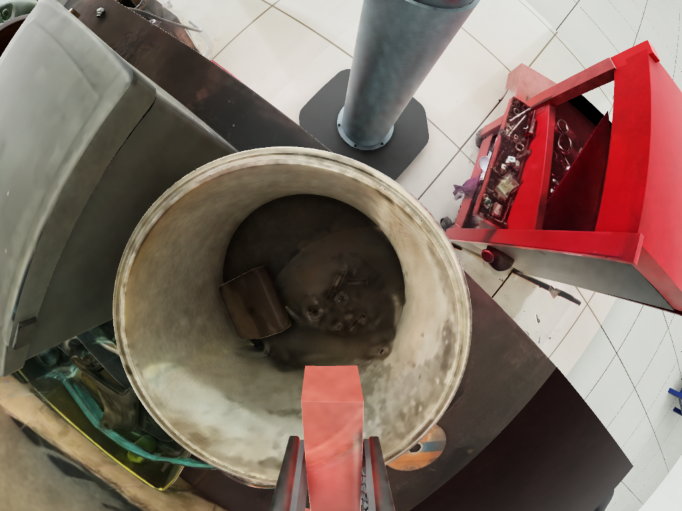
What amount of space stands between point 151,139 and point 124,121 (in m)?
0.028

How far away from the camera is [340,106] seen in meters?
1.072

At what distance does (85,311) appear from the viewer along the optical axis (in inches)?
6.77

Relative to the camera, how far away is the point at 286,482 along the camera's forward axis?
0.085m

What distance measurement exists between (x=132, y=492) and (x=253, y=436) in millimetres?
286

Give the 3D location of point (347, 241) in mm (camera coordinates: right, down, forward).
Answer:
(5, -11, 255)

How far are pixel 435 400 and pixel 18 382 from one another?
1.703 feet

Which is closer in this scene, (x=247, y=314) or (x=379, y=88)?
(x=247, y=314)

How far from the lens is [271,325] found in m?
0.269

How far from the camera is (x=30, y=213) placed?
90 millimetres

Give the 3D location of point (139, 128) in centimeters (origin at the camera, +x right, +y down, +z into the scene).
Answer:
(-9.3, -5.8, 11.4)

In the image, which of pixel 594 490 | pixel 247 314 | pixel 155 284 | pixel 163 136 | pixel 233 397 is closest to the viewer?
pixel 163 136

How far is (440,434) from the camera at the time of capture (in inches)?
14.16

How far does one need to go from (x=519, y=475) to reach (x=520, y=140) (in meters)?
0.801

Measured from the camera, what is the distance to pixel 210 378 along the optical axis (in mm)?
208

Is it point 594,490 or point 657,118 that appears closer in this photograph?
point 657,118

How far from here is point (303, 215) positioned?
0.856ft
